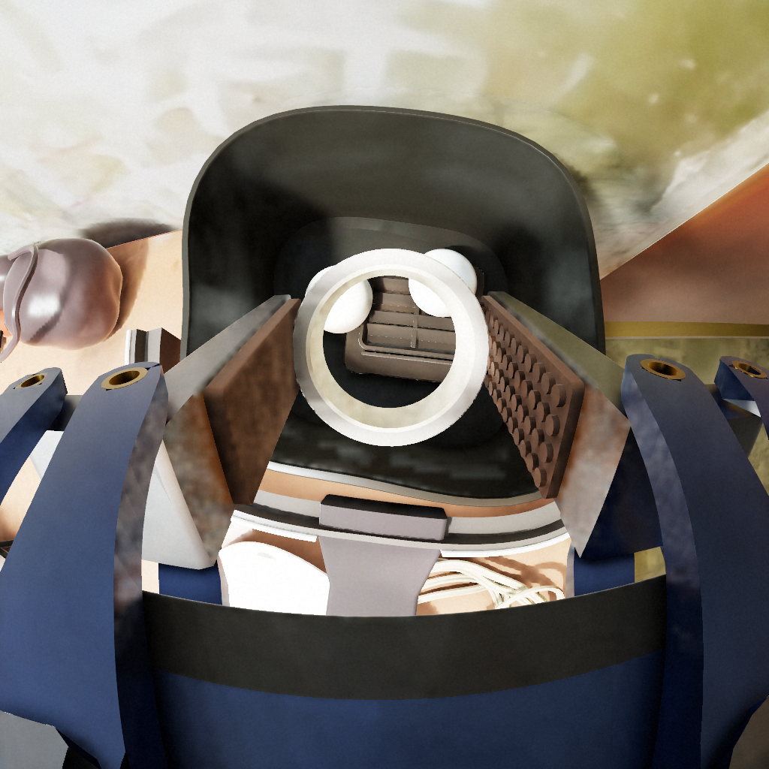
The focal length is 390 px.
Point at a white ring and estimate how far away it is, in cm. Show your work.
Location: (307, 328)
Edges: (391, 248), (391, 445)
Size in the image = 445 − 248 = 197 px
Real size ≈ 4.5 cm
Depth = focal length × real size ÷ size in the image = 390 × 4.5 ÷ 197 = 8.9 cm
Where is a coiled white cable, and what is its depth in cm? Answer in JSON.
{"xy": [520, 591], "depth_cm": 20.7}
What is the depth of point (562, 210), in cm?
14.4
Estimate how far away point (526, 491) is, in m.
0.129
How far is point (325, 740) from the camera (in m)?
0.012
